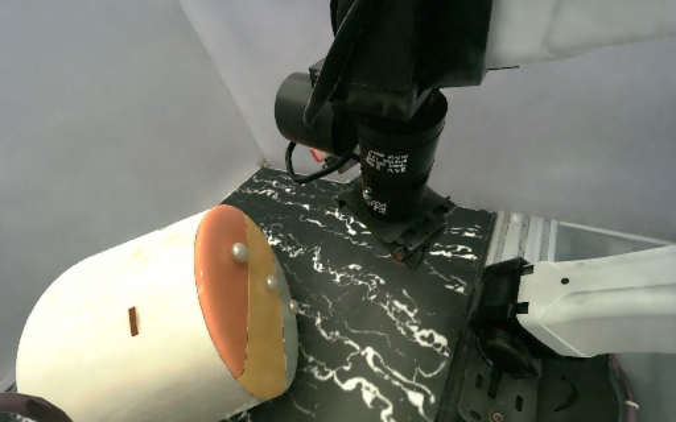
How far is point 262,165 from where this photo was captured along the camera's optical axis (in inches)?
34.59

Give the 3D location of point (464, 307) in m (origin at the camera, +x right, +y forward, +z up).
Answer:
(0.193, 0.358, -0.148)

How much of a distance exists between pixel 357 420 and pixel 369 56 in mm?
390

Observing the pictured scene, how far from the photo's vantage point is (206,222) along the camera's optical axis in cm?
24.3

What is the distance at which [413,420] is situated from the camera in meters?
0.29

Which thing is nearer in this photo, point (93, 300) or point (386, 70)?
point (386, 70)

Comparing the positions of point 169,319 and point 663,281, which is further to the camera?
point 169,319

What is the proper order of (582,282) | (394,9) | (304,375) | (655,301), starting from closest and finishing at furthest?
(394,9), (655,301), (582,282), (304,375)

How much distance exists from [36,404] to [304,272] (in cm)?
38.0

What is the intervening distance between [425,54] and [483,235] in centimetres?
42.5

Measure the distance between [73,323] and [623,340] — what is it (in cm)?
42.0

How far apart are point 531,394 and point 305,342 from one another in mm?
298

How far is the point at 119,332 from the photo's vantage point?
193mm

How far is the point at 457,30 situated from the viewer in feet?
0.28

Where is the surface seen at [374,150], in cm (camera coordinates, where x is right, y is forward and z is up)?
(2.4, 15.4, 3.9)

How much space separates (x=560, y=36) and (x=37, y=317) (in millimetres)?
394

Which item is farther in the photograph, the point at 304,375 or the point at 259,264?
the point at 304,375

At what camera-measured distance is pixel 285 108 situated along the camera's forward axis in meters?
0.18

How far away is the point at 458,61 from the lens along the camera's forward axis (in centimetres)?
9.2

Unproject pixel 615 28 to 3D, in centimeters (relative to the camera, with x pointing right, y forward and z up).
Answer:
(8.5, 7.2, 5.6)

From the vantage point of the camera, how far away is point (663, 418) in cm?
24.2

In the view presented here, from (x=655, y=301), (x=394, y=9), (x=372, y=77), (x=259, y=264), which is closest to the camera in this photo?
(x=394, y=9)

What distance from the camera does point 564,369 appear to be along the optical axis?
0.28 metres
